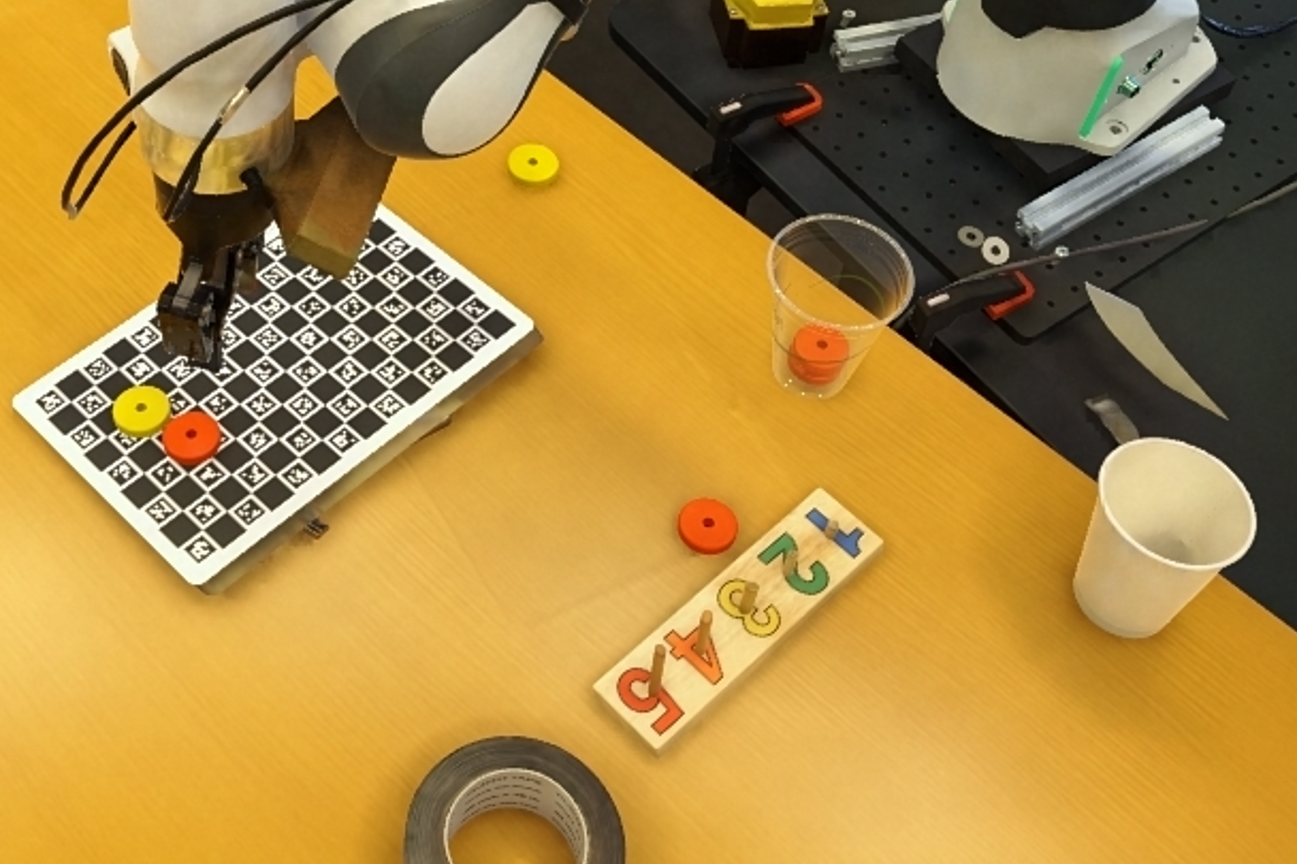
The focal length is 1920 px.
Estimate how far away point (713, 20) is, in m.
1.623
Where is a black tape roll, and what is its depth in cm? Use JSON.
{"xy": [466, 788], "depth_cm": 106.7}
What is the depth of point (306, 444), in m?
1.254
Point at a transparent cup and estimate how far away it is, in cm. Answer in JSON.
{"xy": [843, 278], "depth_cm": 129.8}
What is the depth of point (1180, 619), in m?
1.196
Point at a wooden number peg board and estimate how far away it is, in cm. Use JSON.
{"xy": [707, 658], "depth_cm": 116.2}
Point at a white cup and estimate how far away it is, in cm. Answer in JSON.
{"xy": [1150, 528], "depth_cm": 120.3}
